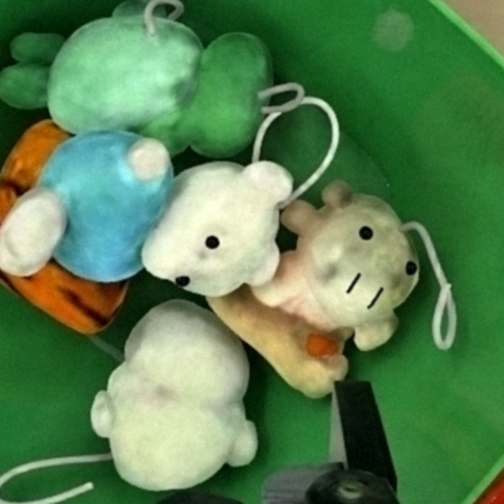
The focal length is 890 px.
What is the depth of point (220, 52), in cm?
25.1
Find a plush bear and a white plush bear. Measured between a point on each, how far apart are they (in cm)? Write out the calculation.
Plush bear: at (149, 213), depth ≈ 22.8 cm
White plush bear: at (161, 409), depth ≈ 25.4 cm
Gap in the image plane ≈ 5.8 cm
Depth gap = 25.4 - 22.8 = 2.6 cm
Distance = √(gap in the image plane² + depth gap²) = √(5.8² + 2.6²) = 6.4 cm
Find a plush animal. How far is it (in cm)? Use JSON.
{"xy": [351, 262], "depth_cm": 24.1}
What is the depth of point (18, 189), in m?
0.25
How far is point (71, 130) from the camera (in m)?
0.25
